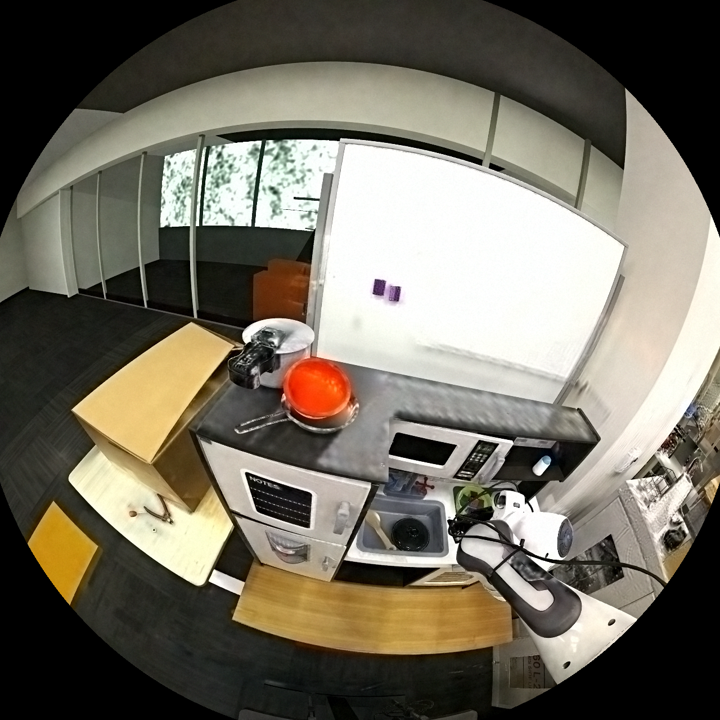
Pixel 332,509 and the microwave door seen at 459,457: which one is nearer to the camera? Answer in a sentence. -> Between the microwave door seen at 459,457 and pixel 332,509, the nearer to the camera turns out to be pixel 332,509.
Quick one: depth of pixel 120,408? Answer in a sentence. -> From the viewpoint of this photo, pixel 120,408 is 550 millimetres away.
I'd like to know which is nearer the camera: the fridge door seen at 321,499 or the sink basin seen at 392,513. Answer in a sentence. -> Looking at the fridge door seen at 321,499 and the sink basin seen at 392,513, what sits nearer the lens is the fridge door.
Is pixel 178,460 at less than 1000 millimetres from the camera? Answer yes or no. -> yes
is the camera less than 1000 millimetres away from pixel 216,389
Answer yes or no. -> yes
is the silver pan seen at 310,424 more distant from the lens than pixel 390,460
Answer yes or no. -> no
